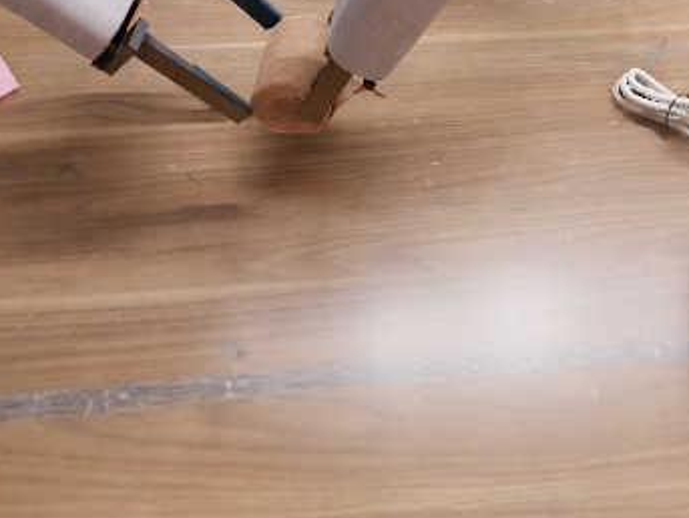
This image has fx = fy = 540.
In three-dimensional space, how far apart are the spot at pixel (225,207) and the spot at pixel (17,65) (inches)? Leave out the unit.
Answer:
11.5
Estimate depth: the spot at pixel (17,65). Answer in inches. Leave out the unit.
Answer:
22.5
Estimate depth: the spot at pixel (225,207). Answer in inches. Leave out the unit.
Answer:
19.3
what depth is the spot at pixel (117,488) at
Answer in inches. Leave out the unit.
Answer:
15.5
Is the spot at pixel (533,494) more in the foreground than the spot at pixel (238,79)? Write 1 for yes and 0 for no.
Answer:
1
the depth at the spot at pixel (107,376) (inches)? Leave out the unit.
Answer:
16.8
